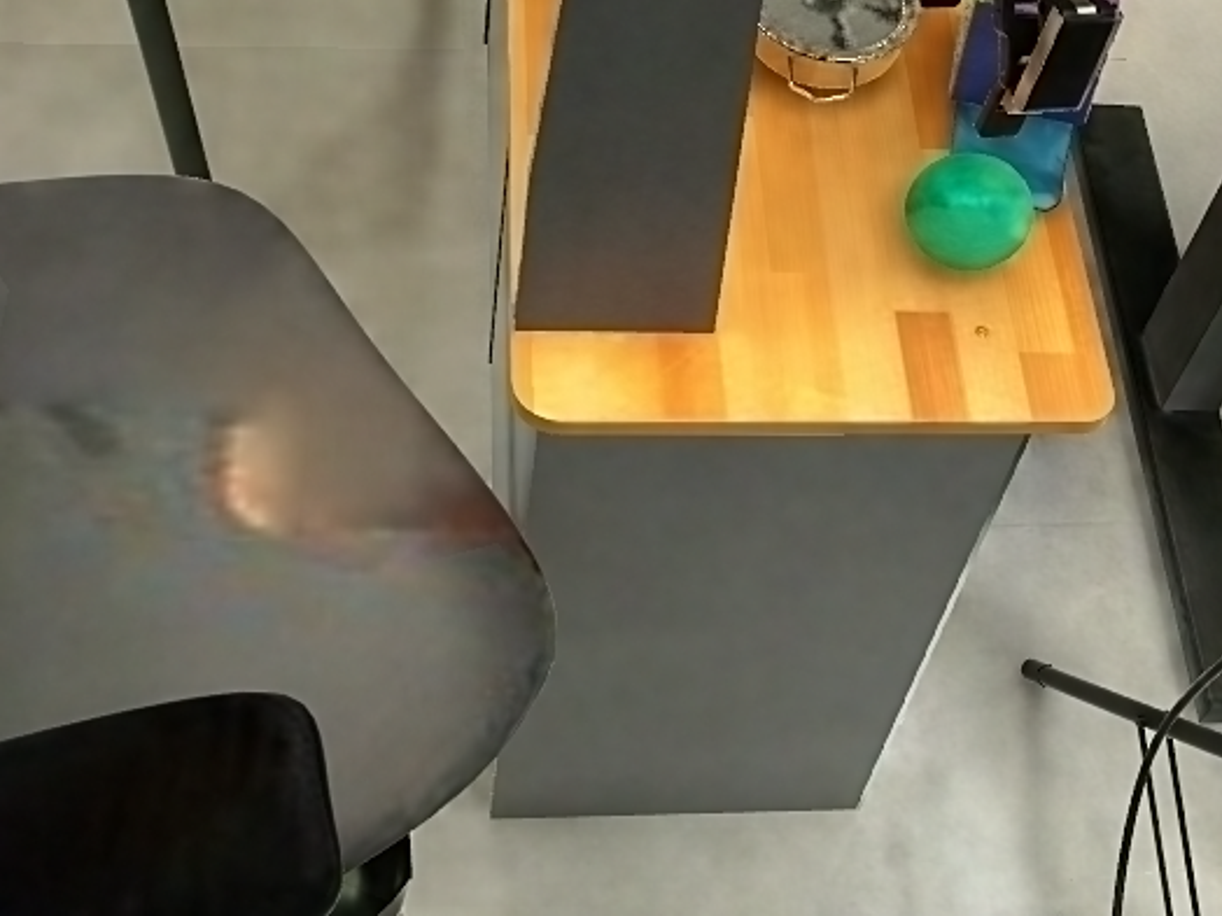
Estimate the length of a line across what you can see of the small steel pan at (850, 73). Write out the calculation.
True size ≈ 6.5 cm
Edges: (762, 62), (881, 74)
Size in pixels = √((881 - 762)² + (74 - 62)²) = 120 px
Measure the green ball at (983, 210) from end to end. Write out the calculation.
True size ≈ 6.3 cm
Edges: (905, 210), (1032, 210)
Size in pixels = 1032 - 905 = 127 px
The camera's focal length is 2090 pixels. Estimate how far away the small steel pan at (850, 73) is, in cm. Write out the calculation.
Depth = focal length × true size / size in pixels = 2090 × 6.5 / 120 = 113.2 cm
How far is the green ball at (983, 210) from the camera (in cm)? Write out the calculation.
Depth = focal length × true size / size in pixels = 2090 × 6.3 / 127 = 103.7 cm
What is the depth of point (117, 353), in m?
1.079
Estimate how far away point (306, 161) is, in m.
1.781
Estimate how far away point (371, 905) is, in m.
1.000
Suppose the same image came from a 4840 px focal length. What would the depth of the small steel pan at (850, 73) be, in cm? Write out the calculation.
Depth = focal length × true size / size in pixels = 4840 × 6.5 / 120 = 262.2 cm
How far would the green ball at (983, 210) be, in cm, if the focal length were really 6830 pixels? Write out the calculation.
Depth = focal length × true size / size in pixels = 6830 × 6.3 / 127 = 338.8 cm
